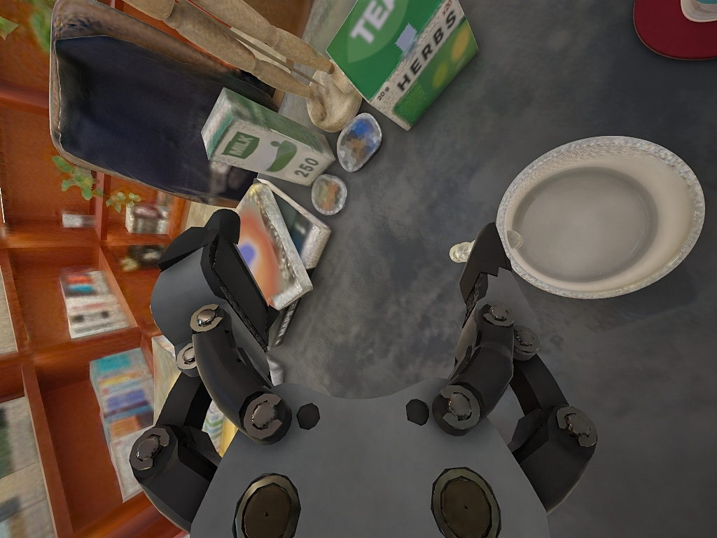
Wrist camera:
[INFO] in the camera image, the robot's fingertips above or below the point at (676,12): below
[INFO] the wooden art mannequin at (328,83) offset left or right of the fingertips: left: 2.9 centimeters
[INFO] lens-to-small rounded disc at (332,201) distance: 34.3 centimeters
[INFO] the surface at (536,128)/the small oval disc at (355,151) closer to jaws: the surface at (536,128)
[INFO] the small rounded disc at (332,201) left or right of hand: left
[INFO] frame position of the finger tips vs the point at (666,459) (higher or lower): higher
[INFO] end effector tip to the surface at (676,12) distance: 24.2 centimeters
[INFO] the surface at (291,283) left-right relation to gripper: left
